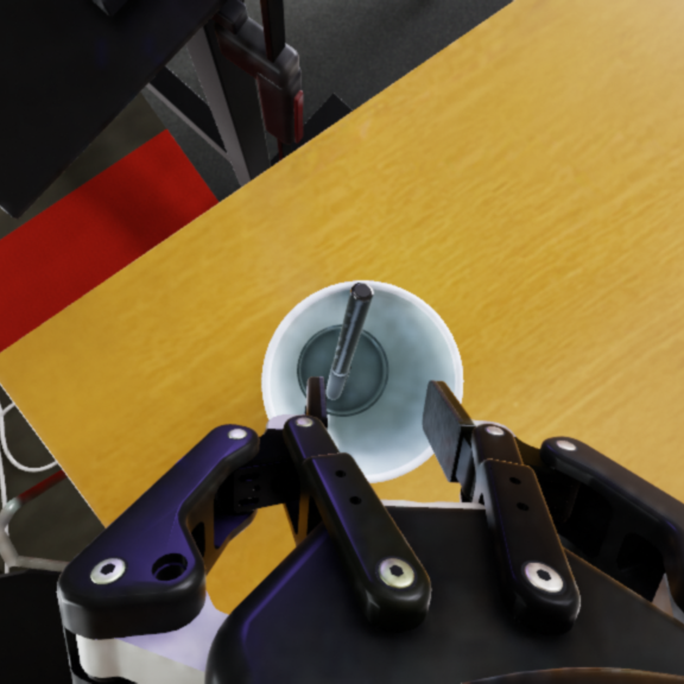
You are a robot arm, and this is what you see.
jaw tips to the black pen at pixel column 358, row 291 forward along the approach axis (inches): 1.4
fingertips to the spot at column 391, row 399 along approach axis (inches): 4.1
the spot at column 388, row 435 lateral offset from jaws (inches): right by 0.8
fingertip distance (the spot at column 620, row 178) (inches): 12.4
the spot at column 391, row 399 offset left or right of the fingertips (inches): right by 1.2
